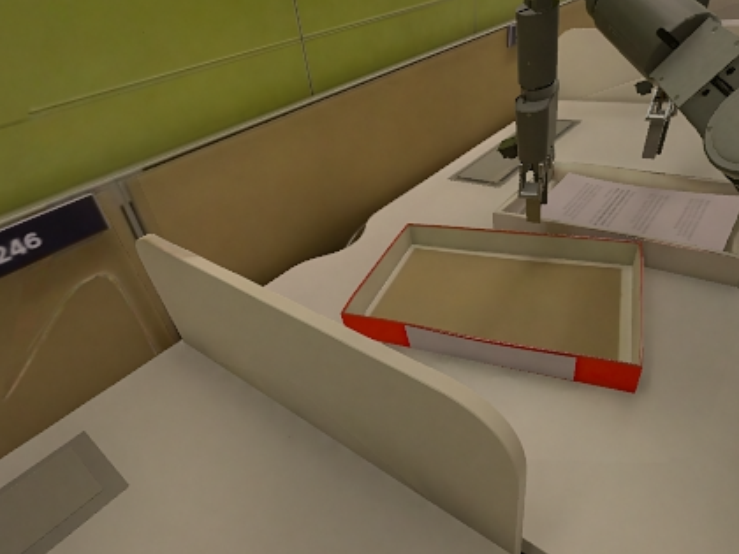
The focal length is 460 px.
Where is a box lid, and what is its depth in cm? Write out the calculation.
Pixel: (470, 291)
Opposite edges: (374, 265), (643, 318)
Size in pixels = sqrt((643 - 374)**2 + (318 - 265)**2) = 274 px
Real size ~ 39.7 cm
Depth = focal length * real size / size in pixels = 460 * 39.7 / 274 = 66.6 cm
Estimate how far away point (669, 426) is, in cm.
48.8
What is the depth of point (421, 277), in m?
0.782
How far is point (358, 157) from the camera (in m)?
0.967
